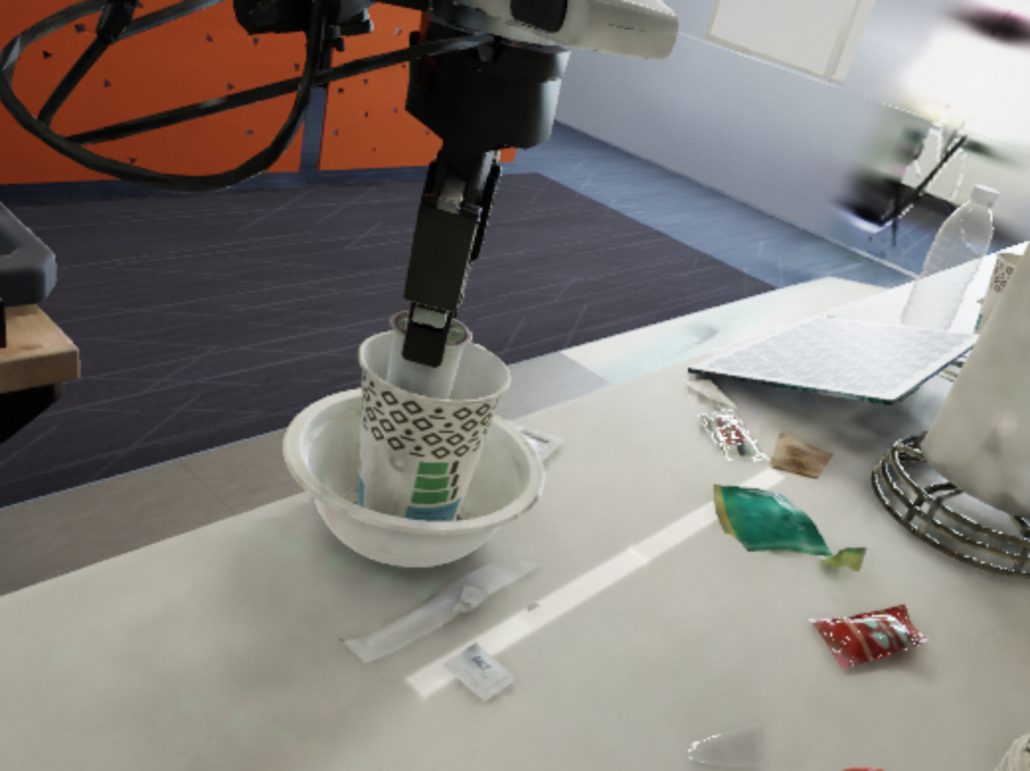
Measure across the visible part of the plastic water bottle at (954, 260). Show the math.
Real span ≈ 5.8 cm
Endpoints: (931, 249), (976, 270)
Apparent span = √((976 - 931)² + (270 - 249)²) = 50 px
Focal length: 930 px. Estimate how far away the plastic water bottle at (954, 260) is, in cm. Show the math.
Depth = focal length · real span / apparent span = 930 · 5.8 / 50 = 107.9 cm
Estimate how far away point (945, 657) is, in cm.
60.9
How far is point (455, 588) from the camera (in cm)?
54.8
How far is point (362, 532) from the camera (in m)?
0.523
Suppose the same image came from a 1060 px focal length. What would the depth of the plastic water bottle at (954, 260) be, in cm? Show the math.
Depth = focal length · real span / apparent span = 1060 · 5.8 / 50 = 123.0 cm
